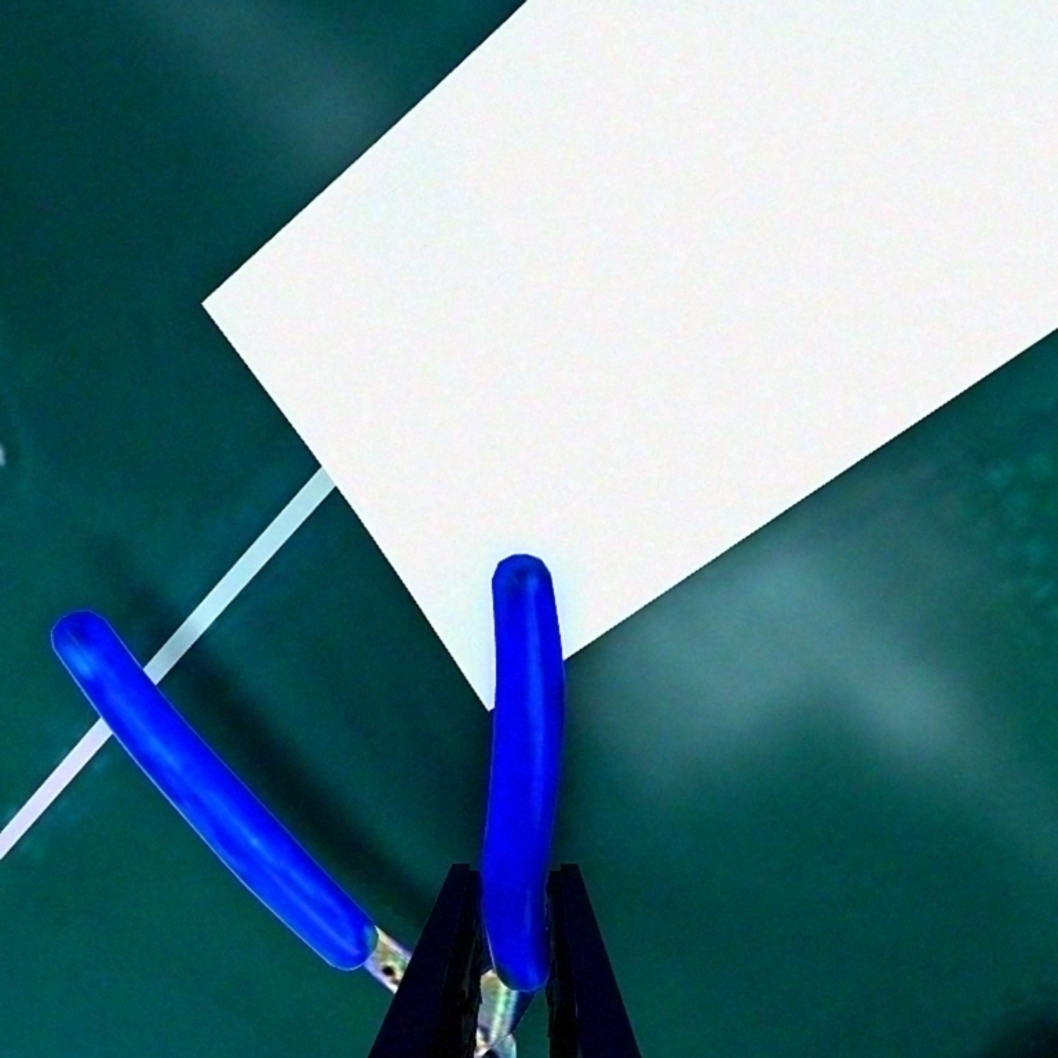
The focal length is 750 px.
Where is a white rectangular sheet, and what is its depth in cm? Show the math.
Location: (445, 194)
Edges: (380, 176), (646, 575)
Size in the image = √((646 − 380)² + (575 − 176)²) = 480 px
Real size ≈ 8.4 cm
Depth = focal length × real size / size in the image = 750 × 8.4 / 480 = 13.1 cm
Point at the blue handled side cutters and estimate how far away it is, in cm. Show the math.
Location: (513, 836)
Edges: (488, 805), (555, 807)
Size in the image = √((555 − 488)² + (807 − 805)²) = 67 px
Real size ≈ 1.3 cm
Depth = focal length × real size / size in the image = 750 × 1.3 / 67 = 14.6 cm
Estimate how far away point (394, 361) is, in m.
0.135
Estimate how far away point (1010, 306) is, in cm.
12.4
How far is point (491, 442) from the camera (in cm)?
13.8
